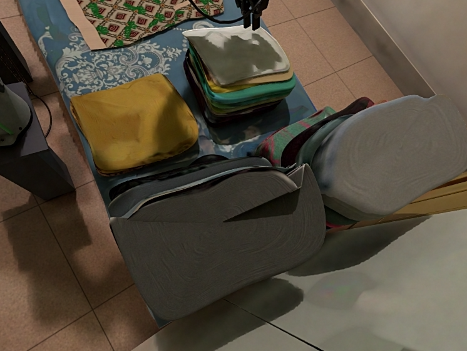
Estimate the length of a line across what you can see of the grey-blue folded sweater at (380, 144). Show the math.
True span ≈ 19.4 cm
Endpoints: (361, 110), (412, 201)
Span in pixels = √((412 − 361)² + (201 − 110)²) = 104 px
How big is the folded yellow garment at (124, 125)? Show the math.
True span ≈ 30.2 cm
Endpoints: (85, 138), (187, 105)
Span in pixels = √((187 − 85)² + (138 − 105)²) = 107 px
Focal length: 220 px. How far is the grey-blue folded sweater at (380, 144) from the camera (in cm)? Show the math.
Distance = focal length × true span ÷ span in pixels = 220 × 19.4 ÷ 104 = 41.0 cm
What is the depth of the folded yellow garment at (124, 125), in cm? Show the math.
Distance = focal length × true span ÷ span in pixels = 220 × 30.2 ÷ 107 = 62.1 cm
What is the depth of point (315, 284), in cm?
52.6
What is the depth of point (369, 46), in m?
1.696
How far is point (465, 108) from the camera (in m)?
1.434
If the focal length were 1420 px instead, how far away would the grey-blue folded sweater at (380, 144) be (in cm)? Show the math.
Distance = focal length × true span ÷ span in pixels = 1420 × 19.4 ÷ 104 = 264.9 cm
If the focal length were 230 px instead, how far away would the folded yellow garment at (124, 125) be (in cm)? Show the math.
Distance = focal length × true span ÷ span in pixels = 230 × 30.2 ÷ 107 = 64.9 cm
